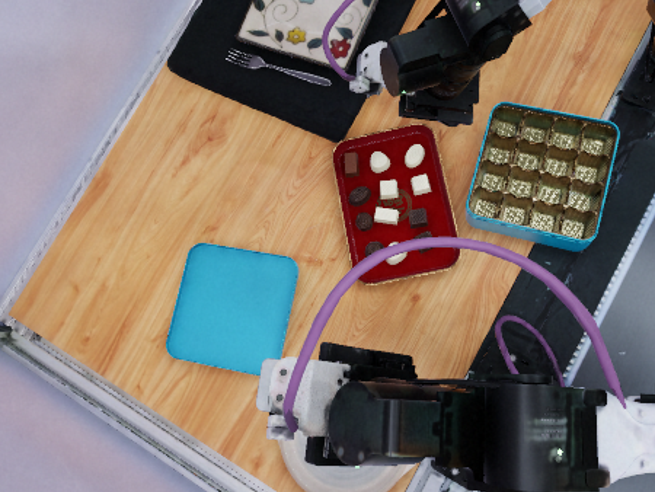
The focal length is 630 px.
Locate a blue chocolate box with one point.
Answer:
[561,239]

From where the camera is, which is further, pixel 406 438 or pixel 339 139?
pixel 339 139

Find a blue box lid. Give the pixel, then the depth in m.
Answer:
(226, 313), 0.995 m

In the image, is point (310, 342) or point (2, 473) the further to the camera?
point (2, 473)

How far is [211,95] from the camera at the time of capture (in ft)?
3.58

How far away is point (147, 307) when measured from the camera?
102.6cm

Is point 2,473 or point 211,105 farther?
point 211,105

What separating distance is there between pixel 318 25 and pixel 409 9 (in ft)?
0.51

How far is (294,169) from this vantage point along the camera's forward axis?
1031 mm

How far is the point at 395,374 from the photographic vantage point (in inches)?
22.35

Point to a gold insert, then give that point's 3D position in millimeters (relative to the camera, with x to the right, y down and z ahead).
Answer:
[539,185], at (307, -88, 908)

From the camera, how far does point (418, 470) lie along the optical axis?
89.0 centimetres

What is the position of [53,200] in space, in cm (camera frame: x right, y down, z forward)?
(-47.5, -8.0, 110.3)

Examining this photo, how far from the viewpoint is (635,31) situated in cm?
97.2

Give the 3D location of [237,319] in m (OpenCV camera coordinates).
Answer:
(-0.140, 0.115, 0.989)

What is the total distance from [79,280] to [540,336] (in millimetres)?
737

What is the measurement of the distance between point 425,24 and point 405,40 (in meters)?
0.03

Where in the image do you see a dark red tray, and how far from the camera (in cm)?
(433, 200), 97.0 cm

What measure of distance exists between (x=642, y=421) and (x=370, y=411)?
0.19m

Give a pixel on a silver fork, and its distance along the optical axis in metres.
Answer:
(325, 82), 1.050 metres

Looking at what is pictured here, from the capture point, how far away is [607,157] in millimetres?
885

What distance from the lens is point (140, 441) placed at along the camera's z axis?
1025mm
